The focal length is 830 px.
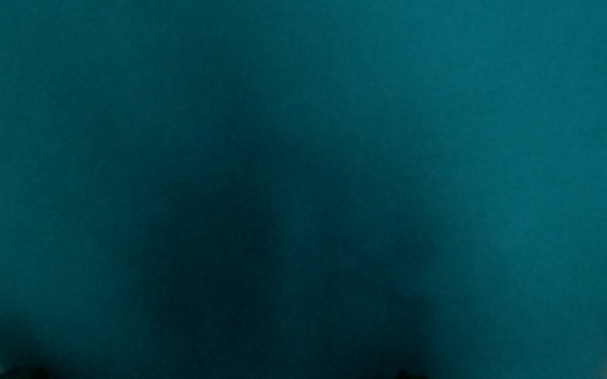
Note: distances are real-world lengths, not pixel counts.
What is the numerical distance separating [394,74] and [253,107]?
23mm

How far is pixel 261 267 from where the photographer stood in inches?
5.48

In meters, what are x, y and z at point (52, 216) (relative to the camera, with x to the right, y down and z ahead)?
(-0.041, 0.004, 0.135)

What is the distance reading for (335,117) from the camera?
133 millimetres

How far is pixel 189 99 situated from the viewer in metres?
0.131

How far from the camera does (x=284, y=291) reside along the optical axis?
141 mm

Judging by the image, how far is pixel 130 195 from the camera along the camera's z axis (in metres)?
0.135

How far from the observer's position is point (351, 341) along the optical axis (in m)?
0.146

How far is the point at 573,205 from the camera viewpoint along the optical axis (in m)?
0.141

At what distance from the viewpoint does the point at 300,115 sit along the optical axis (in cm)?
13.3

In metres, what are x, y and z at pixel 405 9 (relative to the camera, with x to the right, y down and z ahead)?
(0.015, -0.028, 0.129)

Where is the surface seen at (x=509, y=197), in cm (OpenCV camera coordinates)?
(3.4, 0.1, 13.9)

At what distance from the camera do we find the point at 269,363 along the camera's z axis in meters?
0.144
